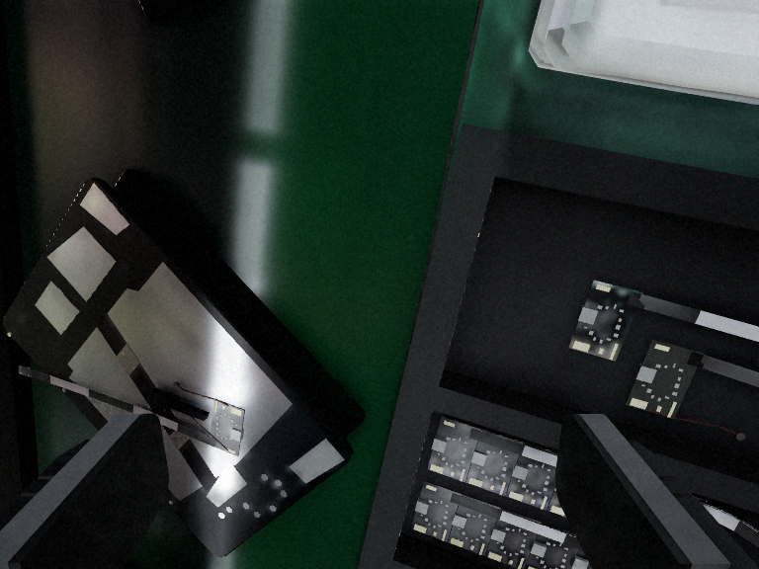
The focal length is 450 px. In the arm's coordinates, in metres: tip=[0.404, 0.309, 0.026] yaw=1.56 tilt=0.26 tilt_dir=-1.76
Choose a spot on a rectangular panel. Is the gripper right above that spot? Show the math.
Rectangular panel: pixel (124, 340)
Where the gripper would land: (434, 296)
Error right in the picture ≈ -0.208 m
Error up in the picture ≈ -0.052 m
Picture right, in the arm's axes = (cos(yaw), sin(yaw)) = (cos(1.56), sin(1.56)) = (0.011, 1.000)
Picture up, in the arm's axes = (-sin(yaw), cos(yaw)) = (-1.000, 0.011)
Move = error right × picture right + error up × picture up = -0.208 × (0.011, 1.000) + (-0.052) × (-1.000, 0.011) = (0.050, -0.209) m
New position = tip + move = (0.404, 0.309) + (0.050, -0.209) = (0.454, 0.100) m
Distance to move = √(0.050² + (-0.209)²) = 0.215 m
Lined up (within 0.02 m)? 0.215 ≥ 0.02, so no
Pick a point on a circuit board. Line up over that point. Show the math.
Circuit board: pixel (652, 376)
Where the gripper would land: (434, 296)
Error right in the picture ≈ 0.102 m
Error up in the picture ≈ -0.037 m
Picture right, in the arm's axes = (cos(yaw), sin(yaw)) = (cos(1.56), sin(1.56)) = (0.011, 1.000)
Picture up, in the arm's axes = (-sin(yaw), cos(yaw)) = (-1.000, 0.011)
Move = error right × picture right + error up × picture up = 0.102 × (0.011, 1.000) + (-0.037) × (-1.000, 0.011) = (0.038, 0.102) m
New position = tip + move = (0.404, 0.309) + (0.038, 0.102) = (0.442, 0.411) m
Distance to move = √(0.038² + 0.102²) = 0.109 m
Lined up to begin with (within 0.02 m)? 0.109 ≥ 0.02, so no
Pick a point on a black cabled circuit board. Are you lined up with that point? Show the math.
Black cabled circuit board: pixel (605, 318)
Where the gripper would land: (434, 296)
Error right in the picture ≈ 0.079 m
Error up in the picture ≈ -0.010 m
Picture right, in the arm's axes = (cos(yaw), sin(yaw)) = (cos(1.56), sin(1.56)) = (0.011, 1.000)
Picture up, in the arm's axes = (-sin(yaw), cos(yaw)) = (-1.000, 0.011)
Move = error right × picture right + error up × picture up = 0.079 × (0.011, 1.000) + (-0.010) × (-1.000, 0.011) = (0.011, 0.079) m
New position = tip + move = (0.404, 0.309) + (0.011, 0.079) = (0.415, 0.388) m
Distance to move = √(0.011² + 0.079²) = 0.080 m
Lined up (within 0.02 m)? 0.080 ≥ 0.02, so no
